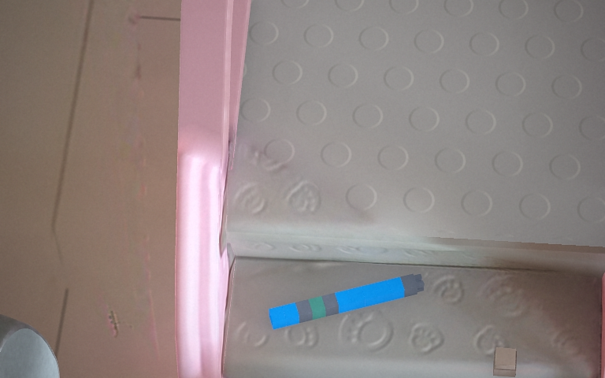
Relative to the camera, the block at (502, 368) sits at a depth of 2.09 m.
The estimated depth of the point at (603, 225) from the camera is 2.04 m.
The depth of the point at (319, 176) is 2.08 m.
